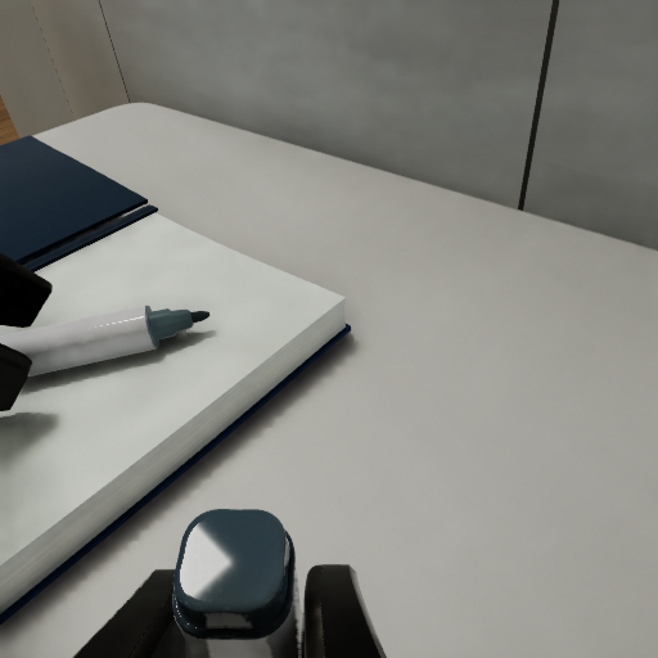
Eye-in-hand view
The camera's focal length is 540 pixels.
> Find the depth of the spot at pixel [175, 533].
Approximately 17 cm.
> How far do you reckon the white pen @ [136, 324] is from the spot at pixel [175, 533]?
Approximately 7 cm.
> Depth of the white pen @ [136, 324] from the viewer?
Approximately 20 cm.
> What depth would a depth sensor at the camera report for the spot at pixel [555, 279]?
Approximately 25 cm.
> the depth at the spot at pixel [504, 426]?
Approximately 19 cm.
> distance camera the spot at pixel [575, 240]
Approximately 27 cm.
